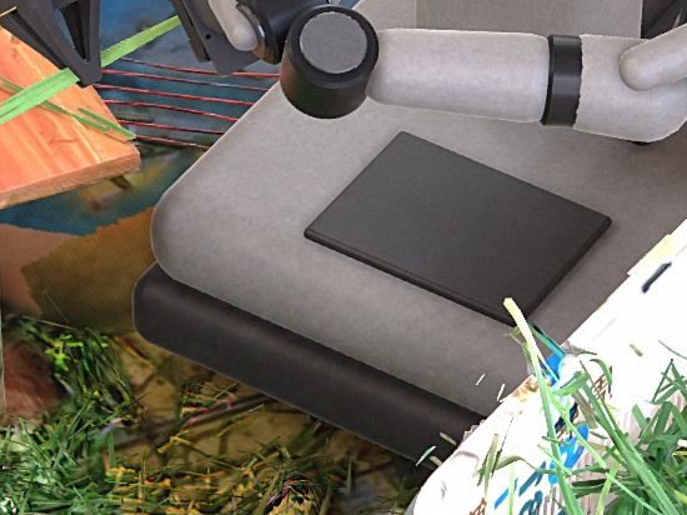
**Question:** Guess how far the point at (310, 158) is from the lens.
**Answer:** The point at (310, 158) is at a depth of 393 cm.

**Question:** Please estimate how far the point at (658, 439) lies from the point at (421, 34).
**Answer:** The direct distance between the point at (658, 439) and the point at (421, 34) works out to 44 cm.

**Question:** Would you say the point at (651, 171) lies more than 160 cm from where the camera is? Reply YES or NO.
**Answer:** YES

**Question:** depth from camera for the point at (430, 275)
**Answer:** The image puts the point at (430, 275) at a depth of 382 cm.

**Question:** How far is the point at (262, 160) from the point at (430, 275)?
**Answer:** The point at (430, 275) lies at a distance from the point at (262, 160) of about 20 cm.

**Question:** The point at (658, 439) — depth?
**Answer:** The point at (658, 439) has a depth from the camera of 362 cm.

